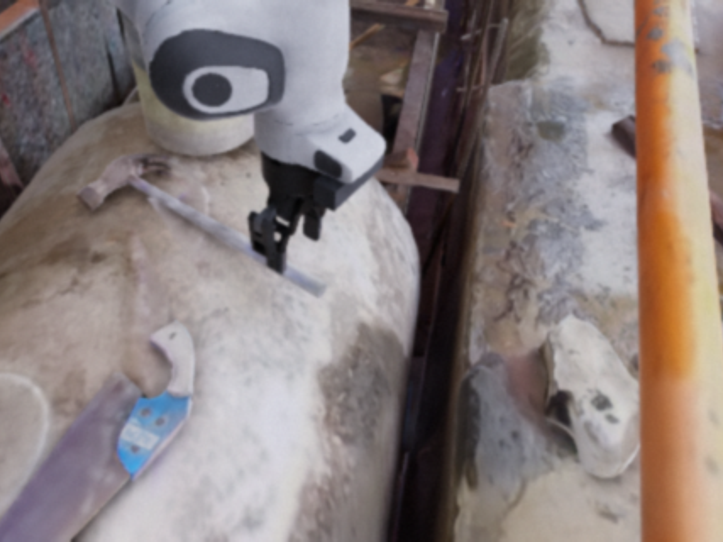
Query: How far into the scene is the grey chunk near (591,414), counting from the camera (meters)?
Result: 0.845 meters
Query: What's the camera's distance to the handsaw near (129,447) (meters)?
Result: 0.669 meters
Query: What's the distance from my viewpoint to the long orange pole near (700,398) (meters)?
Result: 0.620 meters
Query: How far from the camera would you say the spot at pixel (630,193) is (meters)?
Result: 1.252 meters
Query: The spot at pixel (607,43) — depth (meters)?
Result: 1.625 meters
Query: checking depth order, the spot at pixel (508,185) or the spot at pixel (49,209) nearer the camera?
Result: The spot at pixel (49,209)
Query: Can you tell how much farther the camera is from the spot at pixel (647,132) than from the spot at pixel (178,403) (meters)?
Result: 0.159 meters
